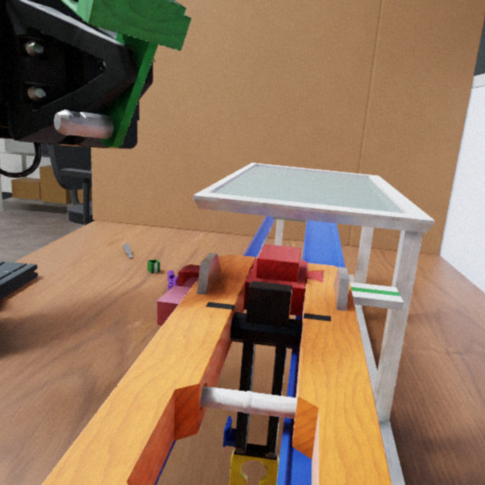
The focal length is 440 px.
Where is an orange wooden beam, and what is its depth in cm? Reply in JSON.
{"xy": [120, 443], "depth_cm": 11.9}
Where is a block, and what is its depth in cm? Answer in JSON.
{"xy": [119, 16], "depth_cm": 16.5}
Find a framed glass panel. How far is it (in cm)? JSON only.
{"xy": [356, 195], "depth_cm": 41.8}
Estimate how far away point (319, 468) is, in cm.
11.7
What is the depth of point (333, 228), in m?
0.49
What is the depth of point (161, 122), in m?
0.96
